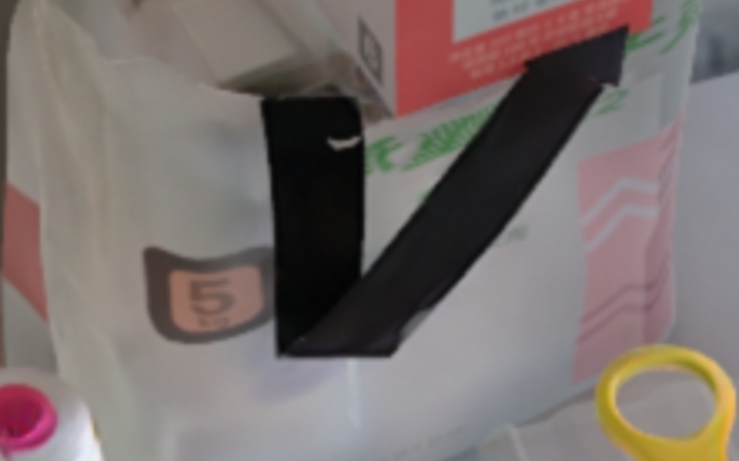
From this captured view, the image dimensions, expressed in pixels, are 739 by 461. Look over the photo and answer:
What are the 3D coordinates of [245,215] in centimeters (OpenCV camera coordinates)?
(-3.8, -0.5, 97.3)

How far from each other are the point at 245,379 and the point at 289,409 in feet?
0.10

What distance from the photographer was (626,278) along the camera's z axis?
110.5 centimetres

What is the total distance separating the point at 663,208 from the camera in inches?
43.33

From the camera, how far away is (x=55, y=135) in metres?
1.08

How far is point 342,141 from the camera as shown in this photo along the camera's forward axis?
94.2 centimetres

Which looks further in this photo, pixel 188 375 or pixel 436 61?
pixel 188 375

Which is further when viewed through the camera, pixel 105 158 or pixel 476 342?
pixel 476 342

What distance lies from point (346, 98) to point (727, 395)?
236mm

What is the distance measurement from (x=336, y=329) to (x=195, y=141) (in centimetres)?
7.5

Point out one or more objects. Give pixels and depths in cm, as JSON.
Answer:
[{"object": "yellow utensil", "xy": [690, 419], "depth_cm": 110.7}]

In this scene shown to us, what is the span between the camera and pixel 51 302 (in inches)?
42.87

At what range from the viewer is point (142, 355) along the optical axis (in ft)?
3.38

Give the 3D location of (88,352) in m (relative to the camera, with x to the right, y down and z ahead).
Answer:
(-0.095, 0.041, 1.069)

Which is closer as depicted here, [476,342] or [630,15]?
[630,15]

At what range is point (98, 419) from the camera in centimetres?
106.7

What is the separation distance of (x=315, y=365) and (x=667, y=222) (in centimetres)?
14.0

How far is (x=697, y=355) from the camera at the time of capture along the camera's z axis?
112.3cm
